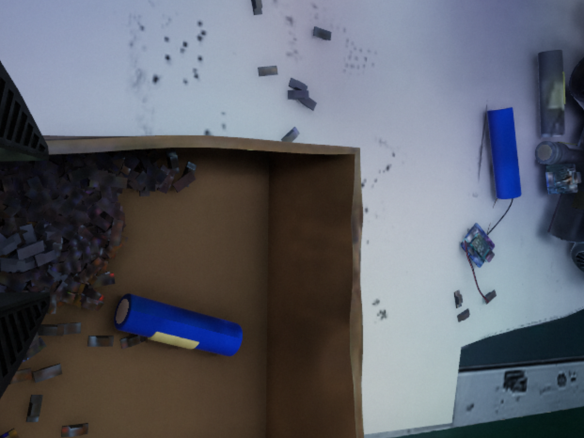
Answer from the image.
please estimate depth for the small square electronic module at pixel (557, 175)
Report lengths in cm. Tell me briefly. Answer: About 53.4 centimeters.
please estimate depth for the spot at (276, 184)
Report lengths in cm. Tell me briefly. Answer: About 38.1 centimeters.
please estimate depth for the spot at (448, 373)
Report lengths in cm. Tell me briefly. Answer: About 49.6 centimeters.
please estimate depth for the spot at (445, 355)
Report lengths in cm. Tell me briefly. Answer: About 49.3 centimeters.
